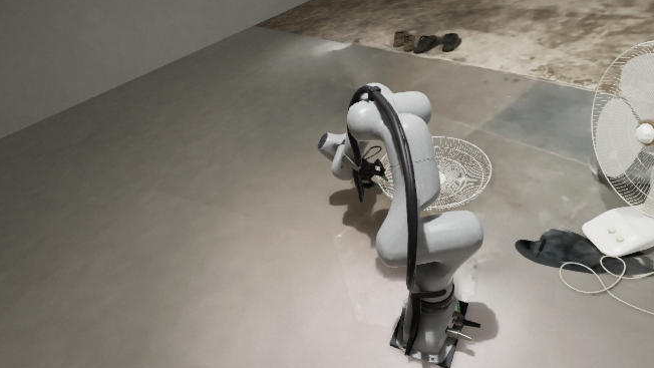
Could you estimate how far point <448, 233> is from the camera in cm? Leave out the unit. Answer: 84.2
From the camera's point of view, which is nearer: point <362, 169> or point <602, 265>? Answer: point <602, 265>
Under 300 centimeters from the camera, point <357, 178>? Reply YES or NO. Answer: YES
